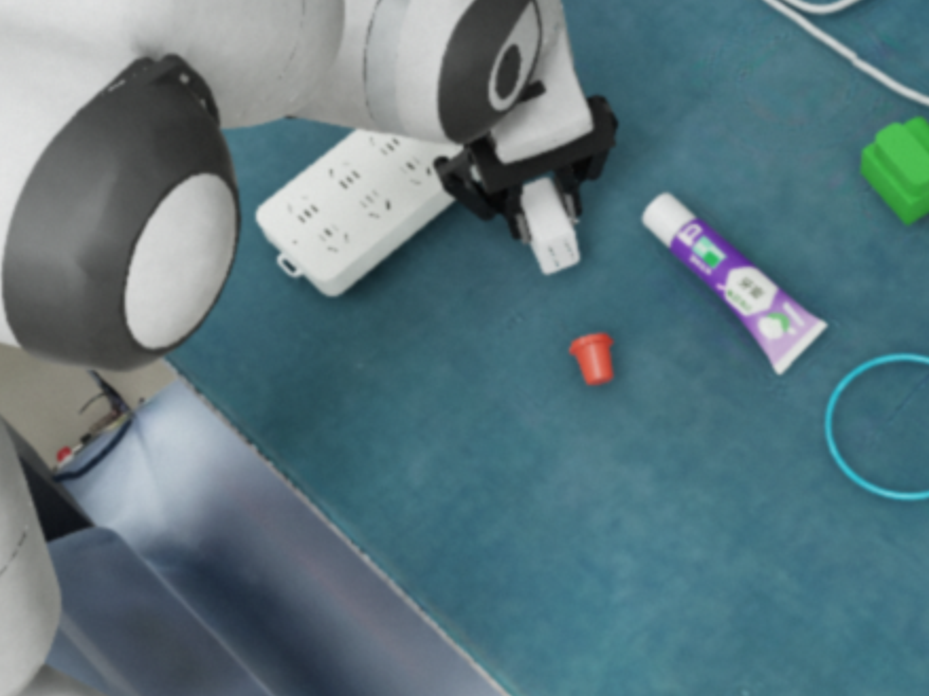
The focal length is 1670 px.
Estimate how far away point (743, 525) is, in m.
1.20
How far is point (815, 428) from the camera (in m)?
1.23
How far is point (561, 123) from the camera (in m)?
1.04
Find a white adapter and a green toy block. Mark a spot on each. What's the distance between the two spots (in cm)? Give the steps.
White adapter: at (544, 233), depth ~ 121.5 cm
Green toy block: at (911, 176), depth ~ 125.1 cm
Difference in the image plane ~ 27.7 cm
Depth difference = 125.1 - 121.5 = 3.6 cm
Distance = sqrt(difference in the image plane**2 + depth difference**2) = sqrt(27.7**2 + 3.6**2) = 27.9 cm
